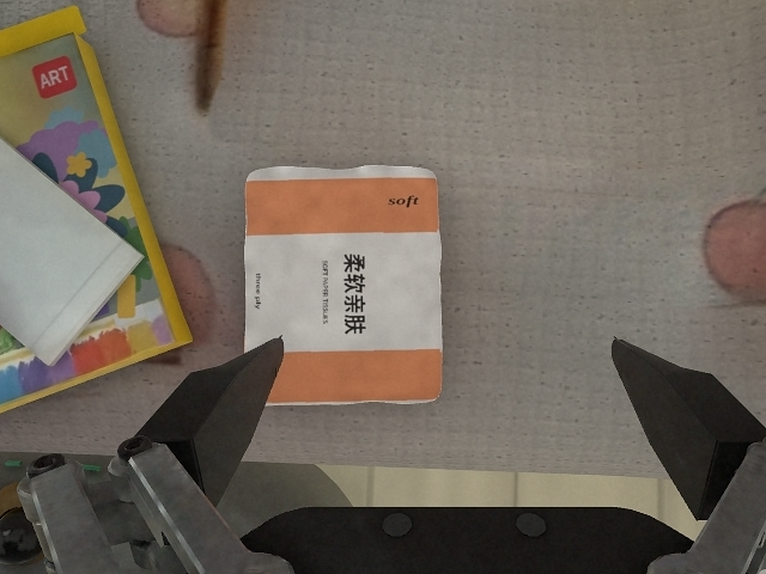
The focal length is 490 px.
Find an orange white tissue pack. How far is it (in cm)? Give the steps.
Location: (315, 234)
Opposite edges: (341, 169), (344, 404)
Apparent size = √((344 − 341)² + (404 − 169)²) = 235 px
Physical size ≈ 10.4 cm
Distance from the camera = focal length × physical size / apparent size = 490 × 10.4 / 235 = 21.7 cm
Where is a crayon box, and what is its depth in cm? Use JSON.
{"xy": [55, 73], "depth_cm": 24.8}
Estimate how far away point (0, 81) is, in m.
0.248
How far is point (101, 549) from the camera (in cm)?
6.2
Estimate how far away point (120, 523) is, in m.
0.089
